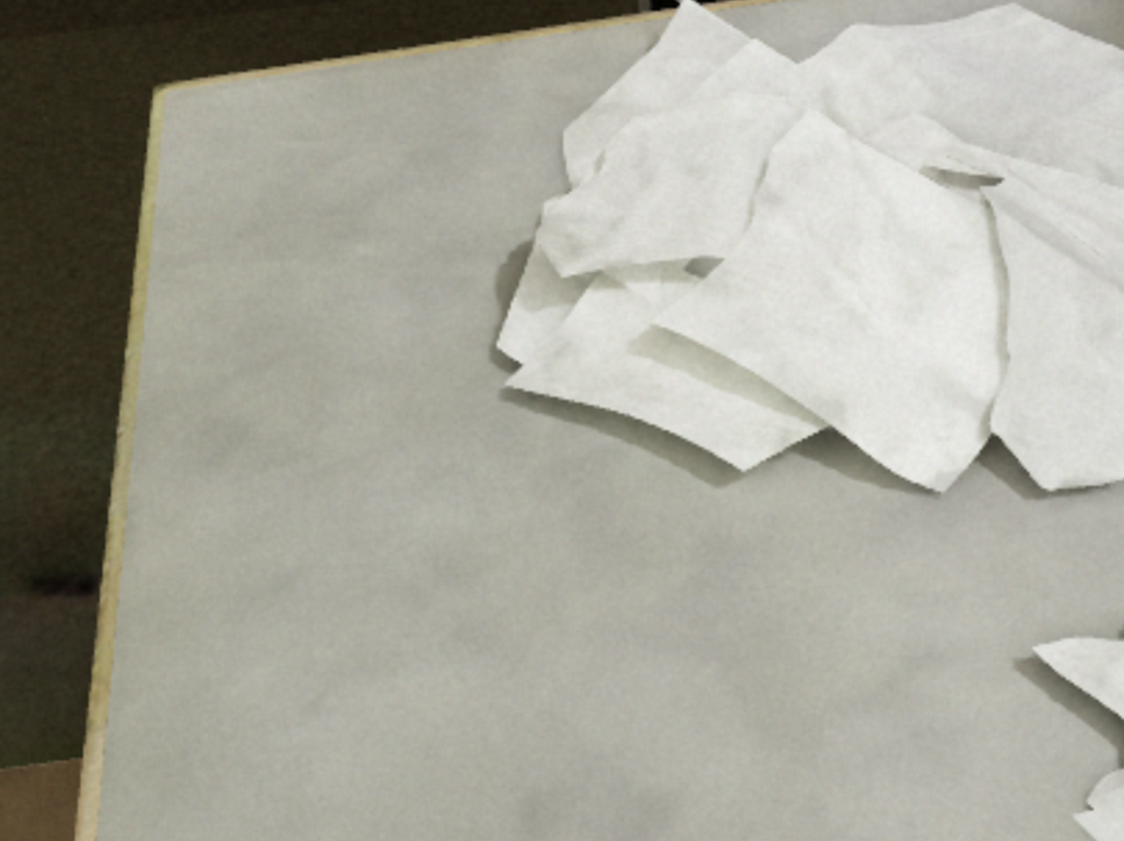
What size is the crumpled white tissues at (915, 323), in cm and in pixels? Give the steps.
True span ≈ 11.2 cm
Edge pixels: (752, 222), (1004, 378)
Span in pixels = √((1004 - 752)² + (378 - 222)²) = 296 px
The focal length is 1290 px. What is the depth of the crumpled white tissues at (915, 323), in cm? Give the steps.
Depth = focal length · true span / span in pixels = 1290 · 11.2 / 296 = 48.8 cm
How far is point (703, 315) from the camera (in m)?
0.477
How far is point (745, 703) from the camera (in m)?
0.409
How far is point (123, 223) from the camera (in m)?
1.868
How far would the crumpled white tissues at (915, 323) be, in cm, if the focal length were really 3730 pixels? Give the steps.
Depth = focal length · true span / span in pixels = 3730 · 11.2 / 296 = 141.1 cm
